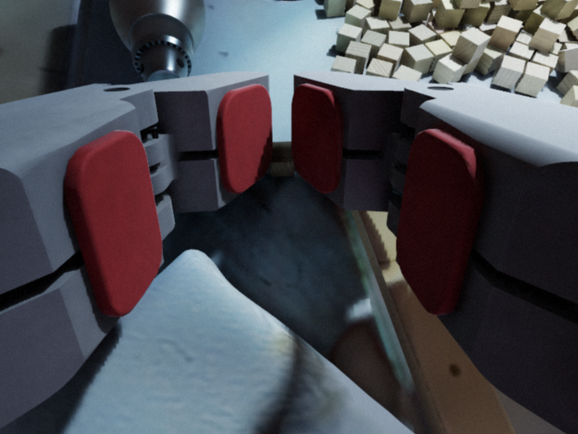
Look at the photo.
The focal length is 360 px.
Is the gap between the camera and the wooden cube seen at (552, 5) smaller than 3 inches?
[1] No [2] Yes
[1] No

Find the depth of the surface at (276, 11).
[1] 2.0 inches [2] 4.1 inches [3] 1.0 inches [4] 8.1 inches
[4] 8.1 inches

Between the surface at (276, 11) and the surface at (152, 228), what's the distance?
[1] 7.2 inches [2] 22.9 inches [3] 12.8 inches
[1] 7.2 inches

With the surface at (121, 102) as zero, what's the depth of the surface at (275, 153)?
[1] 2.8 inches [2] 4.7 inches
[1] 2.8 inches

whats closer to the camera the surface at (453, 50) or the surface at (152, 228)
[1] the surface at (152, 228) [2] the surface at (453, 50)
[1] the surface at (152, 228)

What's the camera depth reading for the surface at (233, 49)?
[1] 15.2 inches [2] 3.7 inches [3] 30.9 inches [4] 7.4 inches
[4] 7.4 inches

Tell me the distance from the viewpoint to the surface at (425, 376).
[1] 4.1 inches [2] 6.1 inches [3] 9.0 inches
[1] 4.1 inches

